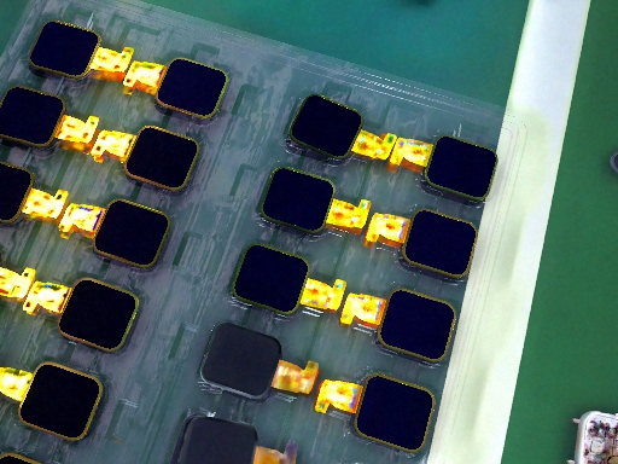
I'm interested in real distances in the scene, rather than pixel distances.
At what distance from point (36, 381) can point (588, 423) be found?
304 millimetres

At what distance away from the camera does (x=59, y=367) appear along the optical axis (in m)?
0.357

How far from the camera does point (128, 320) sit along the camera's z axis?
0.364m

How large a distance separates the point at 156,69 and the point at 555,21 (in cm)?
26.3

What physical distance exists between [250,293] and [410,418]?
0.368ft

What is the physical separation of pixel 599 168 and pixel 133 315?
296mm

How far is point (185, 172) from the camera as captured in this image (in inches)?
15.26

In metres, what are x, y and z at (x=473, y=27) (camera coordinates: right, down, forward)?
(0.110, -0.136, 0.430)

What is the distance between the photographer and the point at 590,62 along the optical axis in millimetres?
424

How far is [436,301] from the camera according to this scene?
1.207ft

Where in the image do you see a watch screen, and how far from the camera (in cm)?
(436,237), 37.8 cm

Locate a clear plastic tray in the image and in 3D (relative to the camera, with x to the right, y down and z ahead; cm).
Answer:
[136,383], at (-9.4, 8.3, 35.5)

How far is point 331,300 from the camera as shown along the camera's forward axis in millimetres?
369

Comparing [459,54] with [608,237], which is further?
[459,54]

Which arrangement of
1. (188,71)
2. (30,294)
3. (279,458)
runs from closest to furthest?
(279,458), (30,294), (188,71)

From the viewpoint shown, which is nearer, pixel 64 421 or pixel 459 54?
pixel 64 421

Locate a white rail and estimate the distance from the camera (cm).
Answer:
(536,97), 41.5 cm

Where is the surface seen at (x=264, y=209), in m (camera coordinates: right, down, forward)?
(-0.026, -0.013, 0.382)

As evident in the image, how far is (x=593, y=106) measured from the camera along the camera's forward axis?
0.415 metres

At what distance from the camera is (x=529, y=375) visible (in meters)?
0.370
